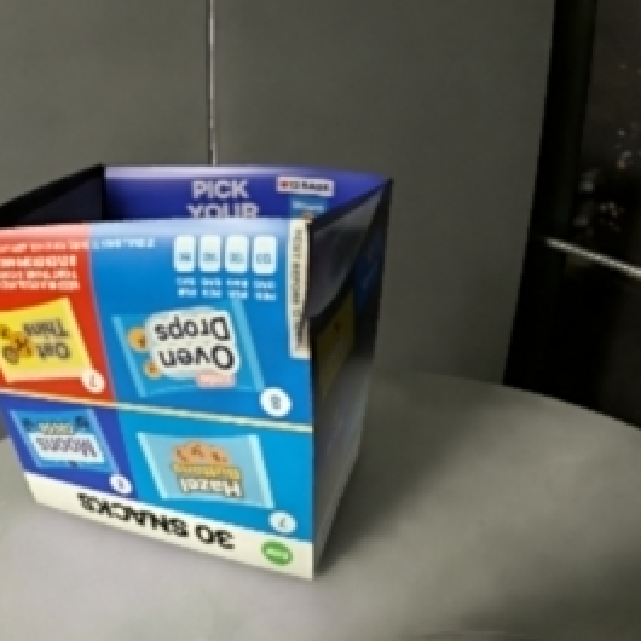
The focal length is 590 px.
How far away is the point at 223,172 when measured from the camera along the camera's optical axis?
0.44 m

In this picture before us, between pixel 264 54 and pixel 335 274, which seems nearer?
pixel 335 274

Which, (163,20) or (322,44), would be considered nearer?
(163,20)

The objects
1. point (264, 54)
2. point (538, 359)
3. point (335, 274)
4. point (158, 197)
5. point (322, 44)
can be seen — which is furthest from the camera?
point (538, 359)

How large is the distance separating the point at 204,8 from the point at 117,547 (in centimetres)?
69.0

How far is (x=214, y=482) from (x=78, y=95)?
54.9 centimetres

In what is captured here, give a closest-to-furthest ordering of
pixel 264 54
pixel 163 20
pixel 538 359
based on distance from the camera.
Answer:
pixel 163 20, pixel 264 54, pixel 538 359

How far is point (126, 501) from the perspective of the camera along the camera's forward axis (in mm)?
388

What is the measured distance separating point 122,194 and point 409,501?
33.7 cm

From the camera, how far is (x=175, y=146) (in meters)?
0.79

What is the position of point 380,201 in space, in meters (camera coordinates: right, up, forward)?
(0.040, 0.080, 0.395)

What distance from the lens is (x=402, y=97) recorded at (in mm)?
1061

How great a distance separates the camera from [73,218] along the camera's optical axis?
1.417 ft

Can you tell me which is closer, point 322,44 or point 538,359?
point 322,44

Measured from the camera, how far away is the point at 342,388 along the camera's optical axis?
36.8 centimetres

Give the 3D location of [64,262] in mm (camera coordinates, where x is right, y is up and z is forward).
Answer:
(-144, 37, 315)

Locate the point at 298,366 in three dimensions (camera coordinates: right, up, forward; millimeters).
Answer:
(-11, -24, 304)

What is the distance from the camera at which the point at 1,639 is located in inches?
11.97

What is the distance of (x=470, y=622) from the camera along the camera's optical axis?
1.081 feet

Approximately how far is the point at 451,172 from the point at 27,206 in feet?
3.29

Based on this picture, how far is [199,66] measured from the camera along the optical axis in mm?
769

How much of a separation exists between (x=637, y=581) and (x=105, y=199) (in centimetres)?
51.0

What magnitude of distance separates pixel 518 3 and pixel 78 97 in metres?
1.02
